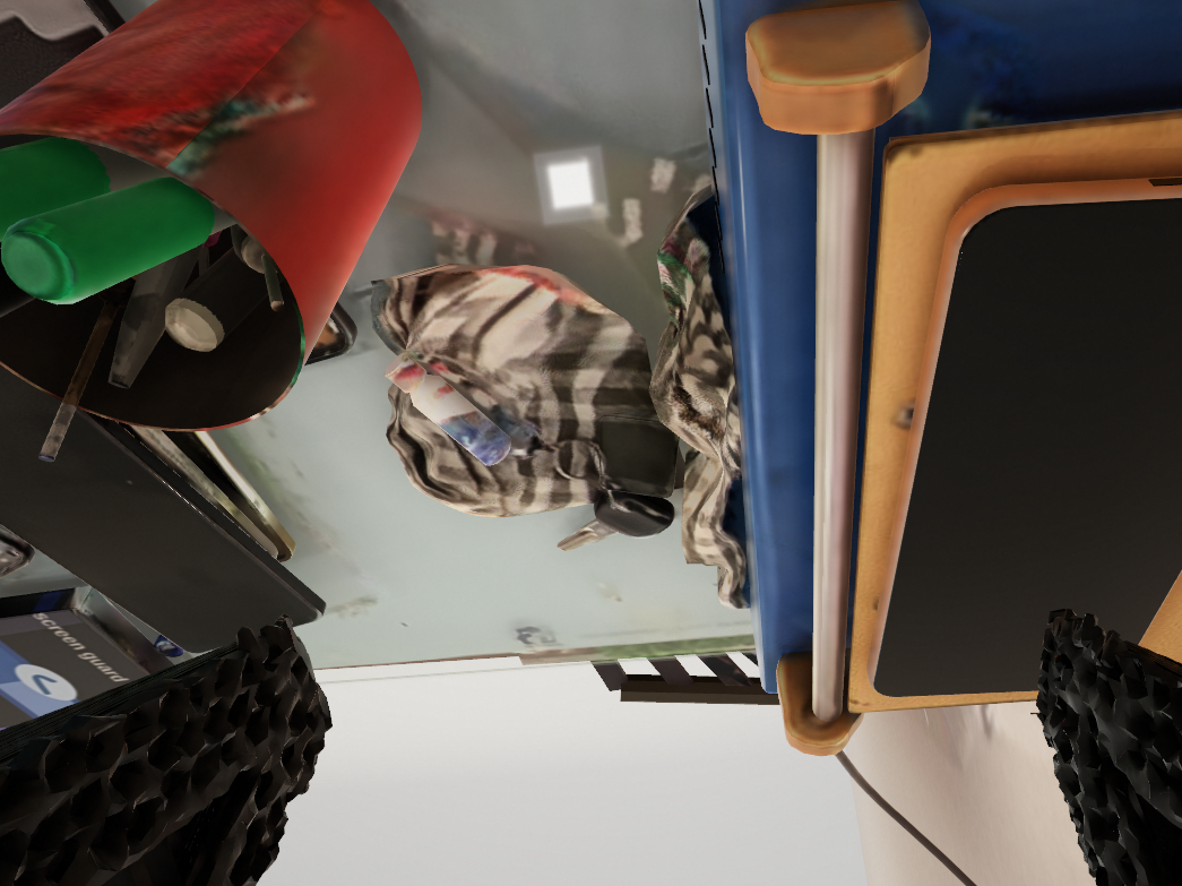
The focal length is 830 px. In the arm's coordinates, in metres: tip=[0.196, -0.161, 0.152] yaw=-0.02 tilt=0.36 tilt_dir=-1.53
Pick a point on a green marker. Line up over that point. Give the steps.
Green marker: pixel (97, 237)
Going straight down, the gripper lands at: (675, 88)
Error right in the picture ≈ -0.085 m
Error up in the picture ≈ 0.031 m (as if seen from straight overhead; perspective puts the point's pixel below the landing spot)
Picture right, in the arm's axes = (cos(yaw), sin(yaw)) = (cos(-0.02), sin(-0.02)) = (1.000, -0.020)
Picture up, in the arm's axes = (-sin(yaw), cos(yaw)) = (0.020, 1.000)
Move = error right × picture right + error up × picture up = -0.085 × (1.000, -0.020) + 0.031 × (0.020, 1.000) = (-0.084, 0.033) m
Goal = tip + move = (0.196, -0.161) + (-0.084, 0.033) = (0.112, -0.128) m
Length of the move = √((-0.084)² + 0.033²) = 0.090 m
Lined up to begin with (within 0.02 m)? 0.090 ≥ 0.02, so no
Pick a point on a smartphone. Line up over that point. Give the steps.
Smartphone: pixel (1161, 328)
Going straight down, the gripper lands at: (675, 88)
Error right in the picture ≈ 0.090 m
Error up in the picture ≈ 0.001 m
Picture right, in the arm's axes = (cos(yaw), sin(yaw)) = (cos(-0.02), sin(-0.02)) = (1.000, -0.020)
Picture up, in the arm's axes = (-sin(yaw), cos(yaw)) = (0.020, 1.000)
Move = error right × picture right + error up × picture up = 0.090 × (1.000, -0.020) + 0.001 × (0.020, 1.000) = (0.090, -0.001) m
Goal = tip + move = (0.196, -0.161) + (0.090, -0.001) = (0.286, -0.162) m
Length of the move = √(0.090² + (-0.001)²) = 0.090 m
Lined up to begin with (within 0.02 m)? 0.090 ≥ 0.02, so no
